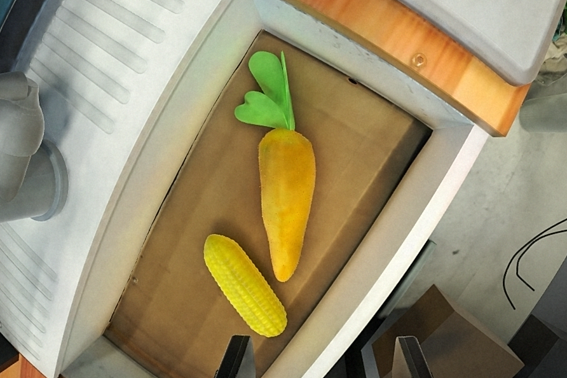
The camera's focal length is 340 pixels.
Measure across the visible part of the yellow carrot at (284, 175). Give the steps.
Physical size ≈ 14.2 cm
Edges: (254, 53), (302, 246)
Size in the image = √((302 − 254)² + (246 − 53)²) = 199 px
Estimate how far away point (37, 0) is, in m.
0.14
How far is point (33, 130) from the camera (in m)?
0.11
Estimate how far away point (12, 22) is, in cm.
13.1
